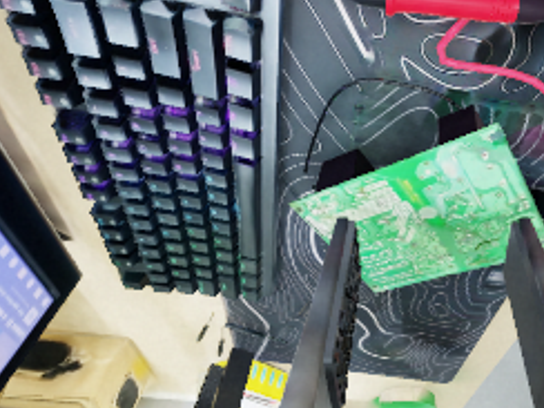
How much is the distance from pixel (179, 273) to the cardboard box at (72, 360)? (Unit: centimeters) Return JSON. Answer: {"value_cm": 29.9}
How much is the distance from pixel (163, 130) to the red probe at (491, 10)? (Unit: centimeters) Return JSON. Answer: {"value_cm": 21.0}
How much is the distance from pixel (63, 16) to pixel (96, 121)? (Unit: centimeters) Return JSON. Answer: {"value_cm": 6.6}
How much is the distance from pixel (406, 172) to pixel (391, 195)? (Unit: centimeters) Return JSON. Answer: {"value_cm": 2.1}
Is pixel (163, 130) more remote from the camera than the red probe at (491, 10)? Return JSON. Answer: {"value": true}
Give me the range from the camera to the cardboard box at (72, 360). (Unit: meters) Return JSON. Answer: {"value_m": 0.652}
